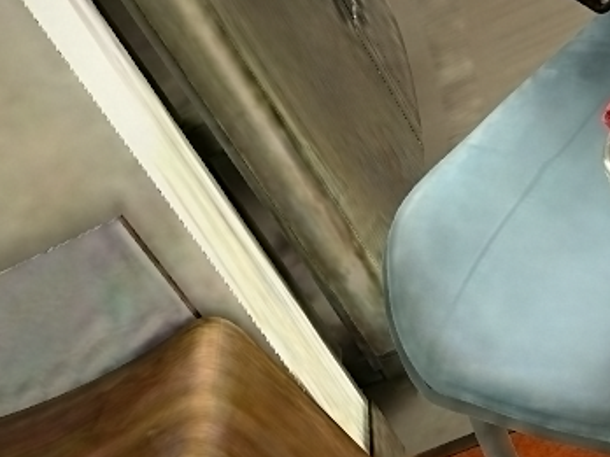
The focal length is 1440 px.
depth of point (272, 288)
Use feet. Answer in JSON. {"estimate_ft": 5.1}
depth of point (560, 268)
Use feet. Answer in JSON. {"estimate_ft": 2.8}
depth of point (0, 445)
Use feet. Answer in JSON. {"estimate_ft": 4.9}
